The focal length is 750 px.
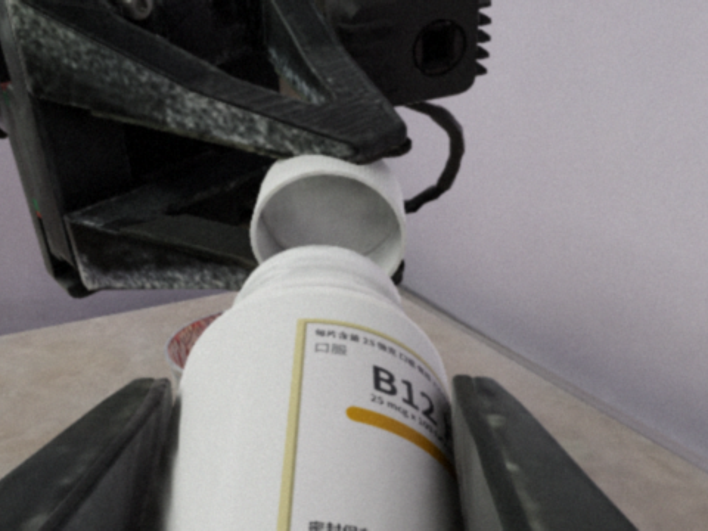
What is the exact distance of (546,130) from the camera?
614 mm

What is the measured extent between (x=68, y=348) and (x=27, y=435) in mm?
147

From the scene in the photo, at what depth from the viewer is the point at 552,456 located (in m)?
0.065

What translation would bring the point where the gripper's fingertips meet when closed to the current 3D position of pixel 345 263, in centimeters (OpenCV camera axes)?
(0.4, -1.9, 1.3)

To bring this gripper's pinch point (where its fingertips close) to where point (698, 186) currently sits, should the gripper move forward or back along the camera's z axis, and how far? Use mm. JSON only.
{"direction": "forward", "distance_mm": 408}

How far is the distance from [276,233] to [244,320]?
0.222 ft

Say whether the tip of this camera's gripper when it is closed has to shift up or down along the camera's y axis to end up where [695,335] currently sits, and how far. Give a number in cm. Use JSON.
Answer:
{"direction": "down", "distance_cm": 2.9}

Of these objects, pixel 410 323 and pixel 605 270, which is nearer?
pixel 410 323

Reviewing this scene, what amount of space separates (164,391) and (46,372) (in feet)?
1.950

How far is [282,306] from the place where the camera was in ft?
0.280

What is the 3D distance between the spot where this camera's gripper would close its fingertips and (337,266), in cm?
2.2

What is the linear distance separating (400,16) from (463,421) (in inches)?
6.71

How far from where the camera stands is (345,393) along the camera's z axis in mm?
74

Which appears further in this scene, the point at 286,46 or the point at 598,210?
the point at 598,210

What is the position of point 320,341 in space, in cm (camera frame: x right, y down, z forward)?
(-0.4, 0.8, 8.0)

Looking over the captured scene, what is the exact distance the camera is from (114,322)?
722 millimetres

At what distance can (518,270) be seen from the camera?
26.59 inches

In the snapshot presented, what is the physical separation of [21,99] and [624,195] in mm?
474

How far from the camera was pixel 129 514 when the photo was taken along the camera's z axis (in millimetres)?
69

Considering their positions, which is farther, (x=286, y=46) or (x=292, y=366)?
(x=286, y=46)

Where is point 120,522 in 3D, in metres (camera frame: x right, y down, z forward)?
(-0.021, 0.023, 0.067)

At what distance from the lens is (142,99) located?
5.75 inches

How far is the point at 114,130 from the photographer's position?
0.591 ft

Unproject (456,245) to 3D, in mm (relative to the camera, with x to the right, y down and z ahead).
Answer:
(103, -20, 755)

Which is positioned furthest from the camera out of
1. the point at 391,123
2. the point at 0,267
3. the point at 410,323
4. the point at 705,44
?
the point at 0,267

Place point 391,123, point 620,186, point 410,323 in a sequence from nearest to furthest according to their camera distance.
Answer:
1. point 410,323
2. point 391,123
3. point 620,186
